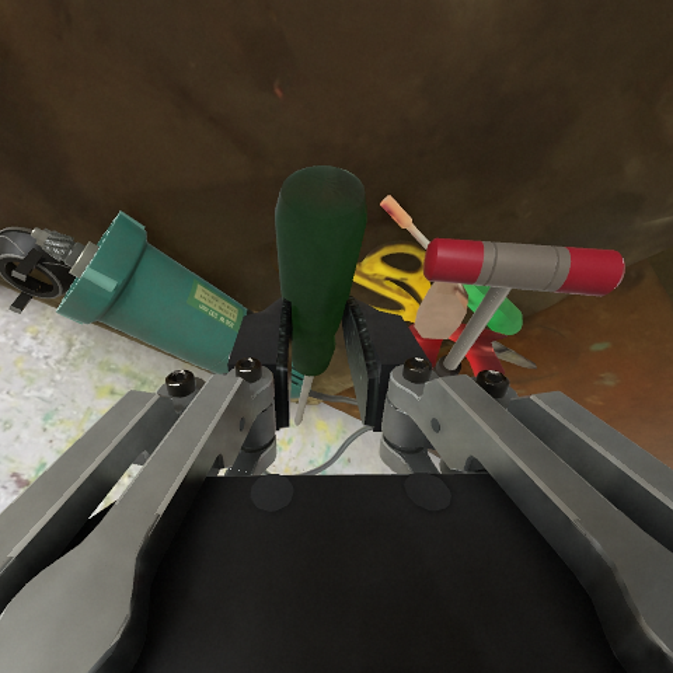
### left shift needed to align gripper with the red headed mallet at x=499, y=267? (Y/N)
N.

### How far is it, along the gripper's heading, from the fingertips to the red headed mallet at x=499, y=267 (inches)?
About 2.6 inches, forward only.

